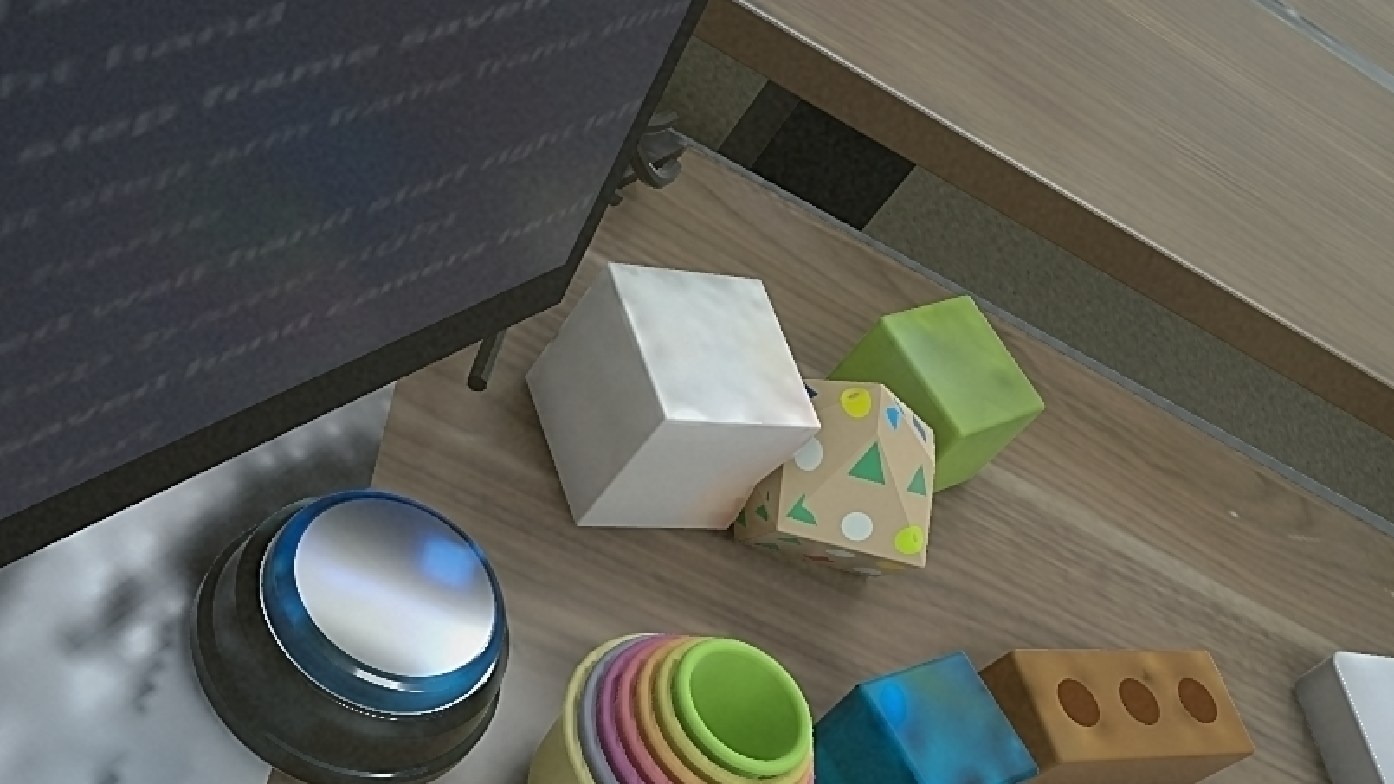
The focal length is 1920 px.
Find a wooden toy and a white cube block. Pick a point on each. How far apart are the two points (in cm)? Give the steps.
Wooden toy: pixel (866, 440), depth ≈ 65.1 cm
White cube block: pixel (638, 390), depth ≈ 61.1 cm
Gap in the image plane ≈ 7.6 cm
Depth gap = 65.1 − 61.1 = 4.0 cm
Distance = √(gap in the image plane² + depth gap²) = √(7.6² + 4.0²) = 8.6 cm
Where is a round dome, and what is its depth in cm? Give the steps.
Position in the image: (413, 674)
Opposite edges: (190, 642), (509, 642)
Size in the image = 509 − 190 = 319 px
True size ≈ 8.8 cm
Depth = focal length × true size ÷ size in the image = 1920 × 8.8 ÷ 319 = 53.0 cm
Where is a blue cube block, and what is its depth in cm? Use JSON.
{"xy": [906, 748], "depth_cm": 59.6}
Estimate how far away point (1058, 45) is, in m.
0.886
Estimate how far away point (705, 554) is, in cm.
67.1
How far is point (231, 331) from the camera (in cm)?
39.6
